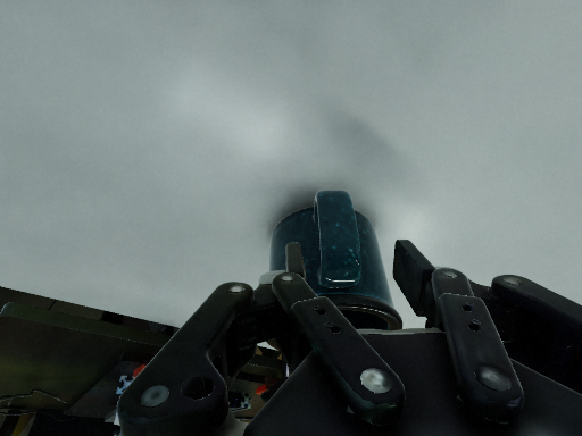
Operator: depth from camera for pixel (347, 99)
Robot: around 200 mm
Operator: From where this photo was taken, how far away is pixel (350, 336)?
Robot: around 85 mm
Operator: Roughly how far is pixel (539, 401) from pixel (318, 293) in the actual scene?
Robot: around 147 mm
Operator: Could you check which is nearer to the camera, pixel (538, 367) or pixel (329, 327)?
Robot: pixel (329, 327)
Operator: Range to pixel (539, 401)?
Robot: around 74 mm
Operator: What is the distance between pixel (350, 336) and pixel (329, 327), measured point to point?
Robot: around 6 mm
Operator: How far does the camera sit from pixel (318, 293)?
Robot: around 216 mm
